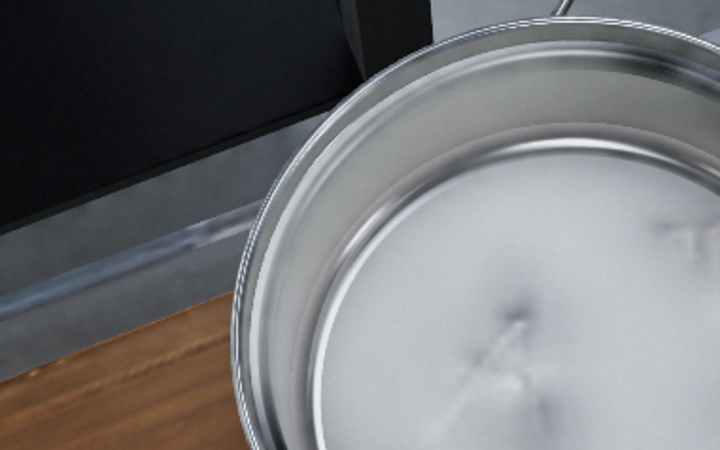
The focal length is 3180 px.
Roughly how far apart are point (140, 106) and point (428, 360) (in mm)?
598

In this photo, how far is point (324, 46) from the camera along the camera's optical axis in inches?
42.80

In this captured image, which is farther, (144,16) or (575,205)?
(144,16)

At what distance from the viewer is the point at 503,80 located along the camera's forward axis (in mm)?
489

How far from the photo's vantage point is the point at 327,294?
1.640 ft

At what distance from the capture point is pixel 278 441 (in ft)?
1.528

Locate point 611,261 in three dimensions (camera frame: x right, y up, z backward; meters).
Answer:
(0.039, -0.006, -0.499)

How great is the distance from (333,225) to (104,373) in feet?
0.197

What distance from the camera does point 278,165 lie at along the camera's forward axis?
1262 mm

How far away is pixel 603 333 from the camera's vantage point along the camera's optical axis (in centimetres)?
49.5

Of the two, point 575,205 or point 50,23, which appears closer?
point 575,205

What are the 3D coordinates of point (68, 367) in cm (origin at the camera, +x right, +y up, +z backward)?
(-4.9, -2.4, -53.3)

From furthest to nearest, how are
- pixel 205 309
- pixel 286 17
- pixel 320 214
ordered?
pixel 286 17, pixel 205 309, pixel 320 214

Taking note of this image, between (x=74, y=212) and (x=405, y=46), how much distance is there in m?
0.249

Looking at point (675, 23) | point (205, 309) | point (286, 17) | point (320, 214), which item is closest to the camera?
point (320, 214)

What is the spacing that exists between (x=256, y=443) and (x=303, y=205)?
1.57 inches

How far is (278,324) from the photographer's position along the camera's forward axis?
480mm

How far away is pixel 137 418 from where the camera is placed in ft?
1.737

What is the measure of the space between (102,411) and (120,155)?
0.553 metres

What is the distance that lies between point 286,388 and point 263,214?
3.0 centimetres

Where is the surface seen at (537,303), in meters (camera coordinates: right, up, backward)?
(0.028, -0.012, -0.497)

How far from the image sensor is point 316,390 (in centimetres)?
49.5

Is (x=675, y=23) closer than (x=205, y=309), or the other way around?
(x=205, y=309)
